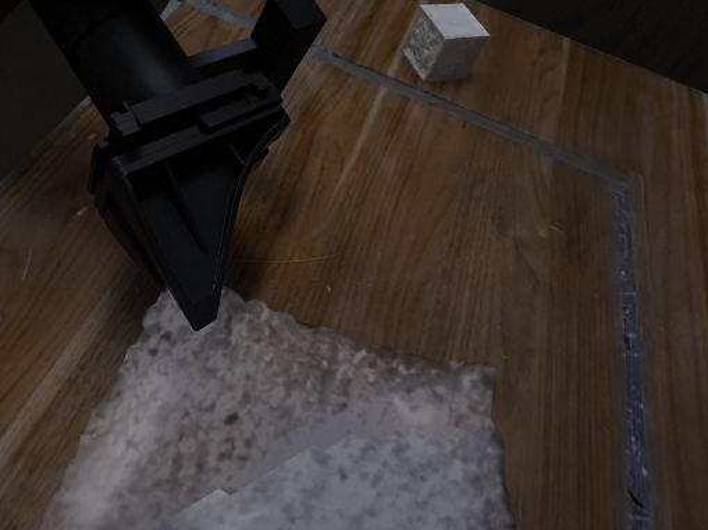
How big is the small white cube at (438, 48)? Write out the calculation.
True size ≈ 8.5 cm
Edge pixels: (421, 79), (464, 4)
Size in the image = sqrt((464 - 421)^2 + (79 - 4)^2) = 86 px
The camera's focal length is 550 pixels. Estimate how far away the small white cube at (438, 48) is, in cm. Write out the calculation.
Distance = focal length * true size / size in the image = 550 * 8.5 / 86 = 54.4 cm
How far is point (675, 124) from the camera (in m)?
0.59
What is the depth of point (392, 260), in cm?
40.8
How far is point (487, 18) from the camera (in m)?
0.65
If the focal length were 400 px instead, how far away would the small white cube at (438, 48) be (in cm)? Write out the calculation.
Distance = focal length * true size / size in the image = 400 * 8.5 / 86 = 39.5 cm
